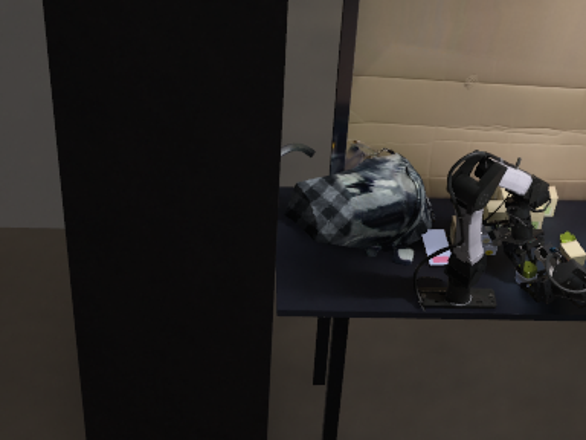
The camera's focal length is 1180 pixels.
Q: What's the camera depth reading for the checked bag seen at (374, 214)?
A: 3.16 metres, roughly.
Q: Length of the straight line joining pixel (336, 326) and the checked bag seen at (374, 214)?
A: Around 0.33 metres.
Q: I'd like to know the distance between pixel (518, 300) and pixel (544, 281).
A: About 0.10 metres, straight-line.
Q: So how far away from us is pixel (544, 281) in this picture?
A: Looks like 3.01 metres.
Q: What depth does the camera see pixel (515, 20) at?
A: I'd say 3.05 metres.
